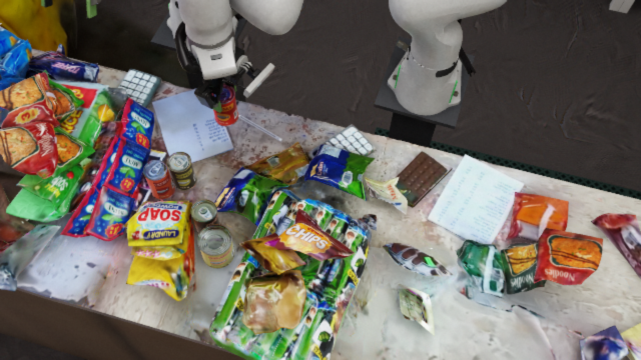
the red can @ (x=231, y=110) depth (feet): 4.5
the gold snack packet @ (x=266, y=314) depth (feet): 3.8
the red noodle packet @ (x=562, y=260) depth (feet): 4.1
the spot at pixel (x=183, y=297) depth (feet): 4.2
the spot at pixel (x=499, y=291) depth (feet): 4.3
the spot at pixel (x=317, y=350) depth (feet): 3.9
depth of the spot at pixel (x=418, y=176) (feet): 4.8
